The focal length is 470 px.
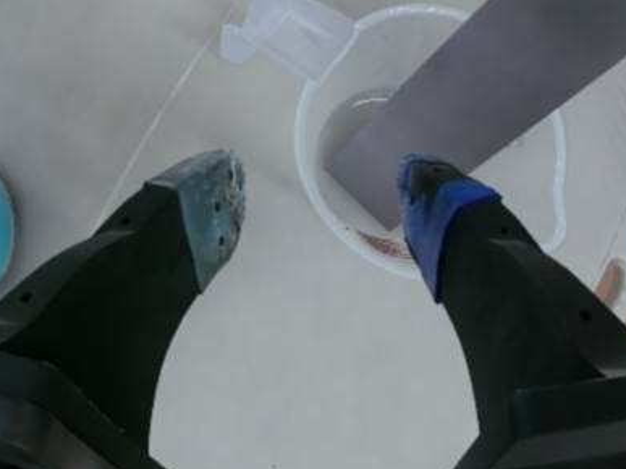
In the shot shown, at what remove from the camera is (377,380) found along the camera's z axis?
0.753ft

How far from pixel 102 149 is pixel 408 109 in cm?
14.9

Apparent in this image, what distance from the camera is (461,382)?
233mm

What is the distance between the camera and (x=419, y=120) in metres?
0.18

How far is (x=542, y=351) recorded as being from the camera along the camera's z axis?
5.8 cm

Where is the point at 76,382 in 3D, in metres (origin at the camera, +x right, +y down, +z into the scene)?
(-0.038, 0.023, 0.066)

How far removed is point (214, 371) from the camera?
0.22m

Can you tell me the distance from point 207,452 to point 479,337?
19.2 centimetres

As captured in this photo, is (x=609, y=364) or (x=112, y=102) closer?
(x=609, y=364)

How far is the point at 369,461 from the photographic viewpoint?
9.08 inches

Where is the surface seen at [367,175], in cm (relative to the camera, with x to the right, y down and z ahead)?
(2.5, -2.7, 20.8)

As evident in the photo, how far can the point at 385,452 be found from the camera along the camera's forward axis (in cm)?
23.1

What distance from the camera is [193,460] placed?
0.23 meters

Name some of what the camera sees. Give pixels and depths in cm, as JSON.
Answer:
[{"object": "metal plate", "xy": [465, 94], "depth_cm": 16.0}]

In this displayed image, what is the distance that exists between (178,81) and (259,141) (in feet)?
0.17

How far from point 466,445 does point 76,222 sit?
239 millimetres

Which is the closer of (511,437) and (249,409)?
(511,437)

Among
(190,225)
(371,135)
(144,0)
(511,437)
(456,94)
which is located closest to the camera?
(511,437)
